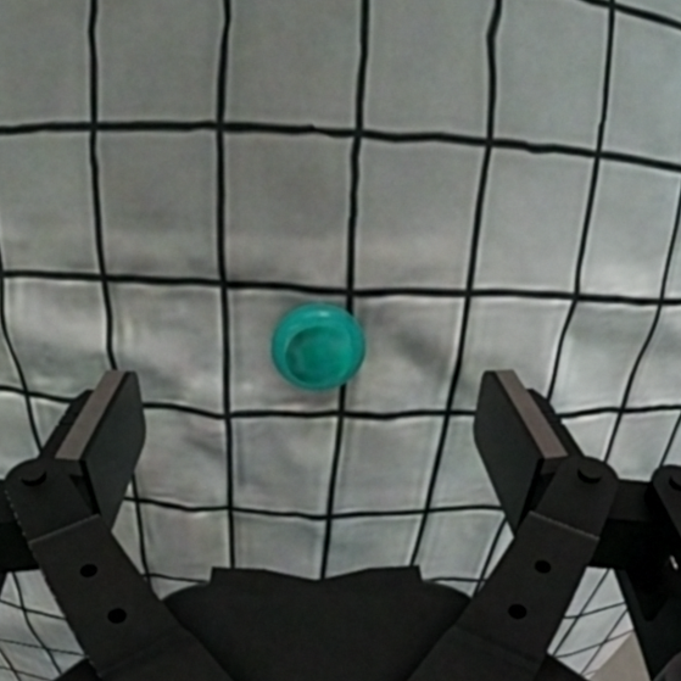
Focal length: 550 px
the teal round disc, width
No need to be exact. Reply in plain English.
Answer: Just about 3cm.
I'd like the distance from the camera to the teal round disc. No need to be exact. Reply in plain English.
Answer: 16cm or so.
